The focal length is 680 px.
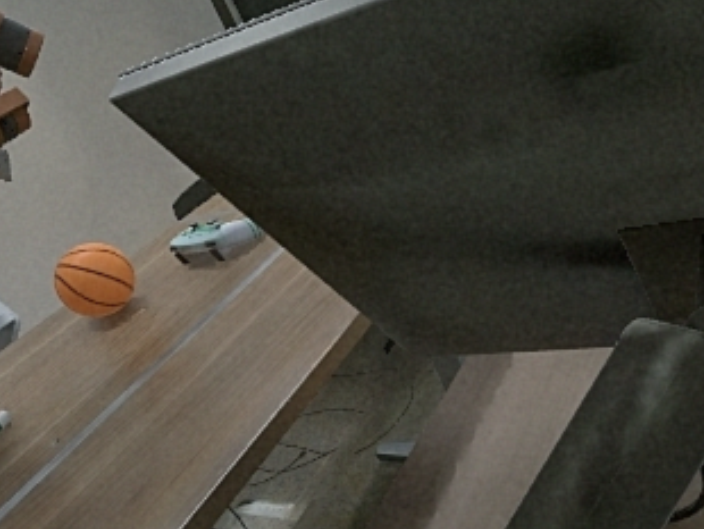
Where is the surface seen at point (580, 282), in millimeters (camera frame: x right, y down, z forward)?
(146, 11, 417)

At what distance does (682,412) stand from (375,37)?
21.7cm

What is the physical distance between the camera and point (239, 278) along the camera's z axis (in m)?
1.03

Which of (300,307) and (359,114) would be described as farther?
(300,307)

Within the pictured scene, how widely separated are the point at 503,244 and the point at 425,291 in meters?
0.10

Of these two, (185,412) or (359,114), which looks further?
(185,412)

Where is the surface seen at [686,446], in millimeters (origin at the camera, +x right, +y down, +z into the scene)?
(142, 76, 271)

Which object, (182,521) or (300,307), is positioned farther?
(300,307)

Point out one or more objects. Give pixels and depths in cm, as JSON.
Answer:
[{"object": "orange ball", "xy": [91, 289], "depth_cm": 106.5}]

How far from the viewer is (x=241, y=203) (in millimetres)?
483

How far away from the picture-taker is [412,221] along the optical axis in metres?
0.41

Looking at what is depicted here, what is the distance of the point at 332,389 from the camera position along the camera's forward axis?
2384 millimetres

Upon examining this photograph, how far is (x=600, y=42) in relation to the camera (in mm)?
283

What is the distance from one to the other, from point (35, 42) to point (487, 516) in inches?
33.36

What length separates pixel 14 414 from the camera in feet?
3.05

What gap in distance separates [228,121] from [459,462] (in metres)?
0.50

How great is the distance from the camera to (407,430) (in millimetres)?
2007

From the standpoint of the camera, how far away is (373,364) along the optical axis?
7.920 feet
